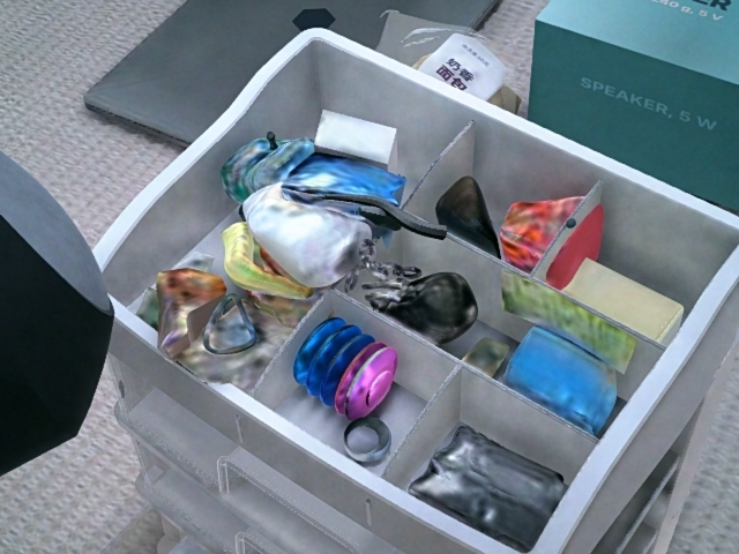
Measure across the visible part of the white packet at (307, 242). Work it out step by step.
Real size ≈ 4.8 cm
Endpoints: (243, 211), (354, 265)
Apparent size = √((354 − 243)² + (265 − 211)²) = 123 px
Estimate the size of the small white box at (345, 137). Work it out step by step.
Real size ≈ 3.2 cm
Endpoints: (317, 130), (397, 152)
Apparent size = √((397 − 317)² + (152 − 130)²) = 83 px
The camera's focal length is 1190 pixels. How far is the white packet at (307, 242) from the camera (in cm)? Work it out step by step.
Distance from the camera = focal length × real size / apparent size = 1190 × 4.8 / 123 = 46.4 cm
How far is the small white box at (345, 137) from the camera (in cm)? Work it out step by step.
Distance from the camera = focal length × real size / apparent size = 1190 × 3.2 / 83 = 45.9 cm
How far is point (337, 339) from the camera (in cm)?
42.7
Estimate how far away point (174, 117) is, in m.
0.819
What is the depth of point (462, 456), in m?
0.407
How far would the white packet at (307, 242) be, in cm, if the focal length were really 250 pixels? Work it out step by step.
Distance from the camera = focal length × real size / apparent size = 250 × 4.8 / 123 = 9.8 cm
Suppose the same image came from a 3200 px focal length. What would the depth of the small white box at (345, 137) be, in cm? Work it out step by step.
Distance from the camera = focal length × real size / apparent size = 3200 × 3.2 / 83 = 123.4 cm
